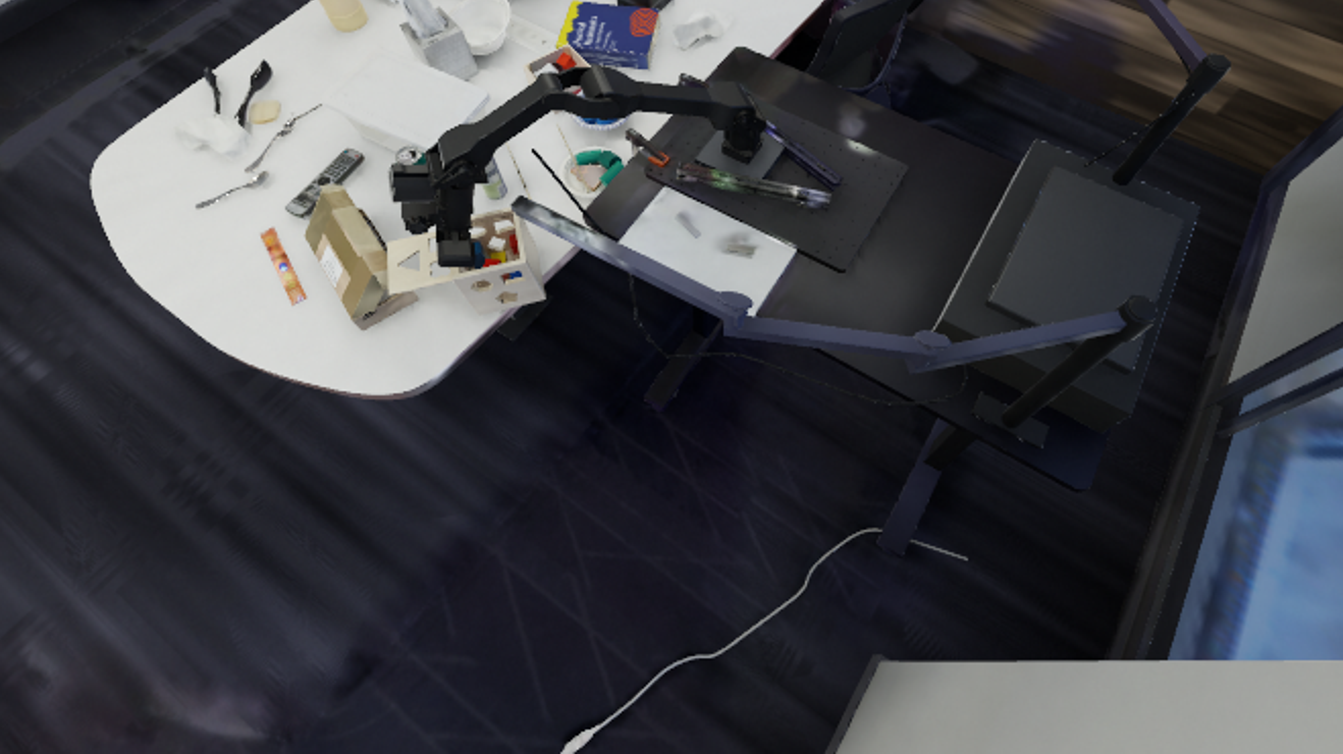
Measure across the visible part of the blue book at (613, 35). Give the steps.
True size ≈ 25.0 cm
Endpoints: (560, 30), (655, 39)
Size in pixels = √((655 − 560)² + (39 − 30)²) = 95 px
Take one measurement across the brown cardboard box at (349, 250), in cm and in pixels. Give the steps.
True size ≈ 27.8 cm
Endpoints: (318, 199), (389, 315)
Size in pixels = √((389 − 318)² + (315 − 199)²) = 136 px
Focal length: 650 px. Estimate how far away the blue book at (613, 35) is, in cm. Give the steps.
Distance from the camera = focal length × true size / size in pixels = 650 × 25.0 / 95 = 171.1 cm
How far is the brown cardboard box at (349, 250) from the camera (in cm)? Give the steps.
Distance from the camera = focal length × true size / size in pixels = 650 × 27.8 / 136 = 132.9 cm
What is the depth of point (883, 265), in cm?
122.8
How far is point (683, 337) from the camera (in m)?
2.151
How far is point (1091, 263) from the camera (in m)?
1.105
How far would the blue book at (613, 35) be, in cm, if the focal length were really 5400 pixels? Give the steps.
Distance from the camera = focal length × true size / size in pixels = 5400 × 25.0 / 95 = 1421.1 cm
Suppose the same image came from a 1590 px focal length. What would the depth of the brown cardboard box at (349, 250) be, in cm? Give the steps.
Distance from the camera = focal length × true size / size in pixels = 1590 × 27.8 / 136 = 325.0 cm
